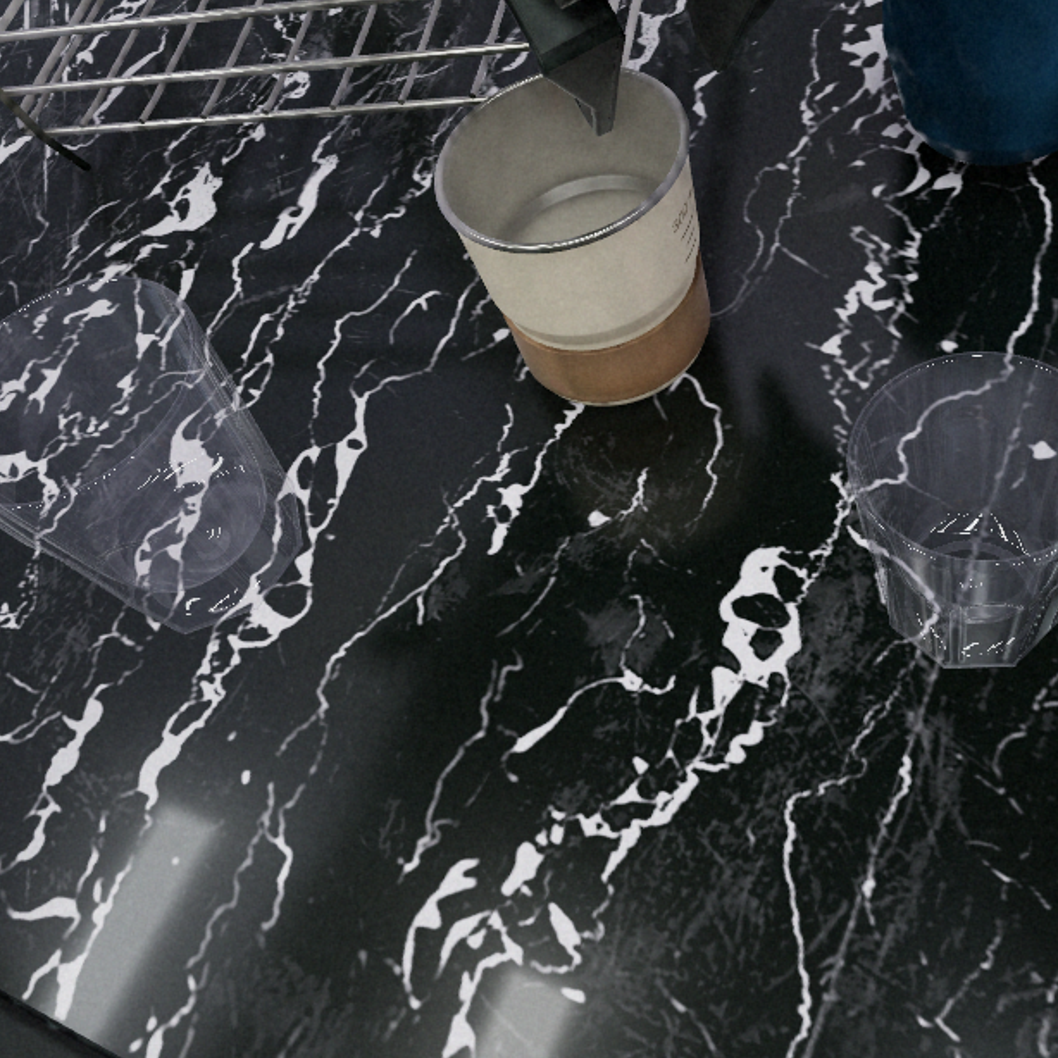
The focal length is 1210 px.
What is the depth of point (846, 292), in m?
0.42
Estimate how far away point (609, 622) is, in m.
0.37
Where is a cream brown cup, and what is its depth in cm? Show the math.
Pixel: (509, 178)
Opposite edges: (469, 251), (697, 225)
Size in pixels = √((697 - 469)² + (251 - 225)²) = 229 px
Actual size ≈ 7.0 cm
Depth = focal length × actual size / size in pixels = 1210 × 7.0 / 229 = 37.0 cm
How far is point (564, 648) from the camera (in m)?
0.37
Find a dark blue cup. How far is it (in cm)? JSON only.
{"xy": [986, 71], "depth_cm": 38.0}
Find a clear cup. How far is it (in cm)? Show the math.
Pixel: (989, 533)
Opposite edges: (904, 637), (1032, 358)
Size in pixels = √((1032 - 904)² + (637 - 358)²) = 307 px
Actual size ≈ 8.3 cm
Depth = focal length × actual size / size in pixels = 1210 × 8.3 / 307 = 32.7 cm
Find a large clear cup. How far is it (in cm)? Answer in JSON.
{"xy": [138, 412], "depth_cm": 40.4}
